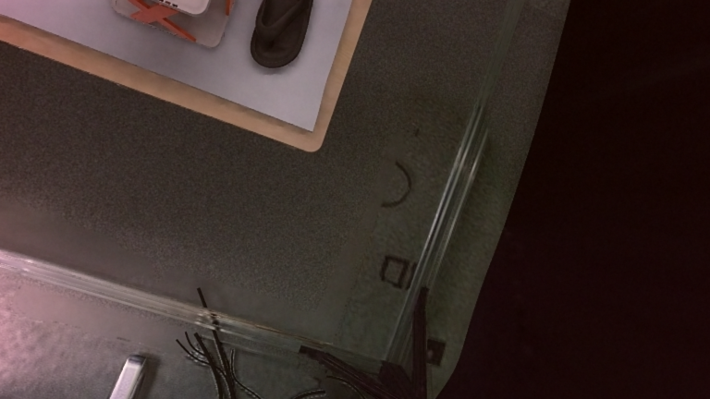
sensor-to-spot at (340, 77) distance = 100 cm.
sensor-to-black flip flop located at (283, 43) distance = 94 cm.
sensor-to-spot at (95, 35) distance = 89 cm.
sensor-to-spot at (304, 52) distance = 97 cm.
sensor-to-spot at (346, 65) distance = 100 cm.
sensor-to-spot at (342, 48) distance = 100 cm.
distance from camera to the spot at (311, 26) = 97 cm.
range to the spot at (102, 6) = 89 cm.
